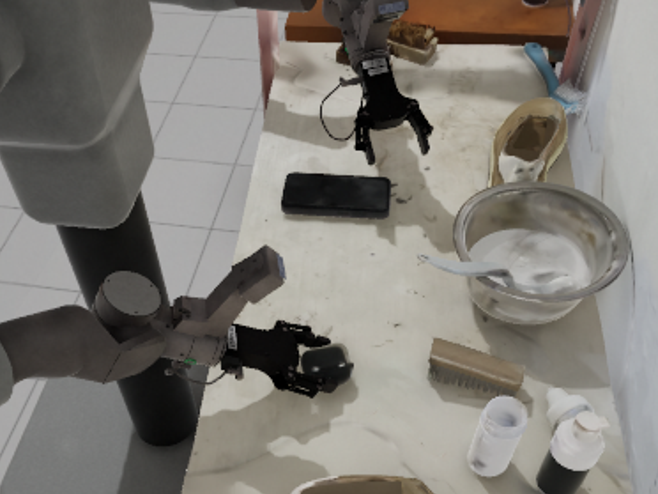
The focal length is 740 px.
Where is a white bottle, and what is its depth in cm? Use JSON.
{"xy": [490, 432], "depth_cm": 77.0}
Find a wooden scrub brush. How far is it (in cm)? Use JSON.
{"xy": [480, 376], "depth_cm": 88.3}
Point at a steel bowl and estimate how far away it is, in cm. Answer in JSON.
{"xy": [575, 232], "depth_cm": 100.0}
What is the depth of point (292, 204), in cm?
111.1
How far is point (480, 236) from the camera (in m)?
1.029
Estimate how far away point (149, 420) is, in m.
1.374
